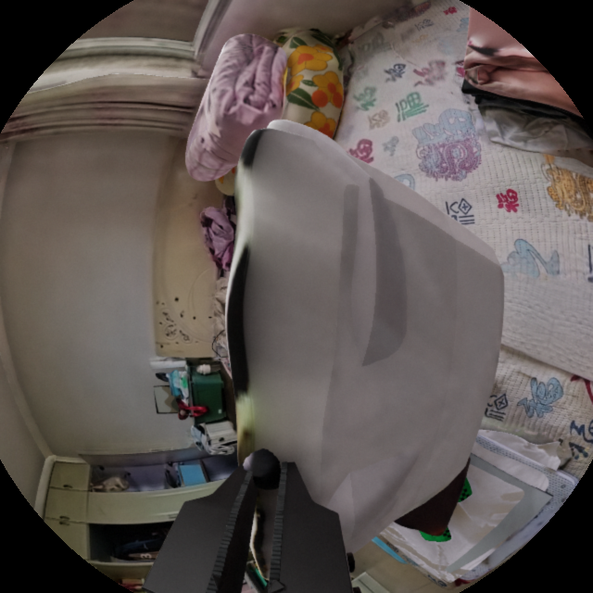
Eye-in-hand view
Which is farther out, the point at column 251, row 238 or the pink folded quilt at column 253, row 98? -> The pink folded quilt at column 253, row 98 lies farther out.
Need to know the nearer one: the green storage box at column 204, row 388 or the point at column 459, row 367. -> The point at column 459, row 367 is nearer.
Judge whether the point at column 380, row 118 lies more than 9 in away from the camera. -> Yep.
Guess how far the point at column 365, row 345 is from the lens. -> Looks like 2.7 in.
The point at column 498, row 450: more than 5.2 in from the lens or not? -> Yep.
Give me the direct distance from the point at column 459, row 367 to the pink folded quilt at column 253, row 98. -> 29.3 in
How far do you reckon the point at column 380, row 118 is from the green storage box at column 204, row 388? -> I'd say 74.1 in.
